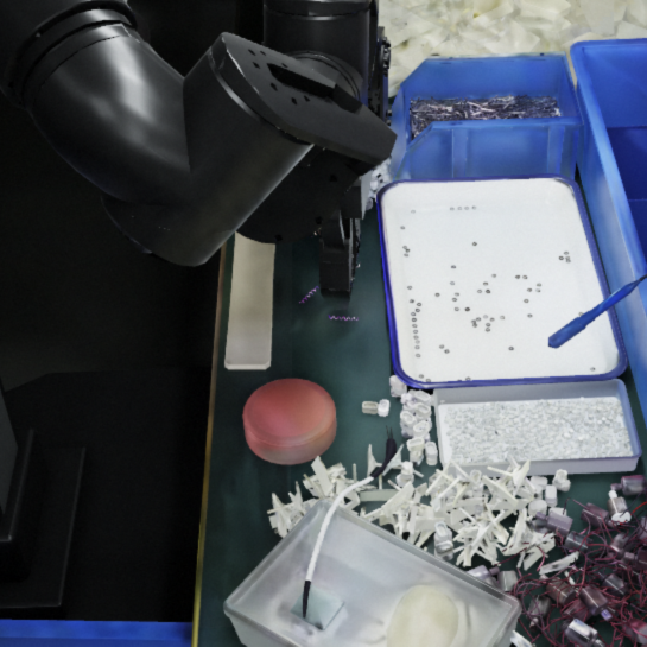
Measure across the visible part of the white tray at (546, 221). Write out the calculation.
Physical span: about 20.8 cm
Edges: (384, 285), (604, 275)
Apparent span = sqrt((604 - 384)^2 + (285 - 275)^2) = 220 px
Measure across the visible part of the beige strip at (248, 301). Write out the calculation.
Physical span: about 4.1 cm
Edges: (230, 300), (272, 303)
Apparent span = sqrt((272 - 230)^2 + (303 - 300)^2) = 42 px
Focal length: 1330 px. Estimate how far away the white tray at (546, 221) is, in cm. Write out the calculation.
Depth = focal length * physical span / apparent span = 1330 * 20.8 / 220 = 125.7 cm
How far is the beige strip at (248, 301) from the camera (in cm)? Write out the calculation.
Depth = focal length * physical span / apparent span = 1330 * 4.1 / 42 = 129.8 cm
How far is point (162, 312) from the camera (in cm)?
238.5
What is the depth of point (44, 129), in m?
0.71
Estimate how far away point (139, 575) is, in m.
1.60
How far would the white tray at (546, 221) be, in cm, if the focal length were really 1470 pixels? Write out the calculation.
Depth = focal length * physical span / apparent span = 1470 * 20.8 / 220 = 139.0 cm
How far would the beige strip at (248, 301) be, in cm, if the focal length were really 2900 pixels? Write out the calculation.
Depth = focal length * physical span / apparent span = 2900 * 4.1 / 42 = 283.1 cm
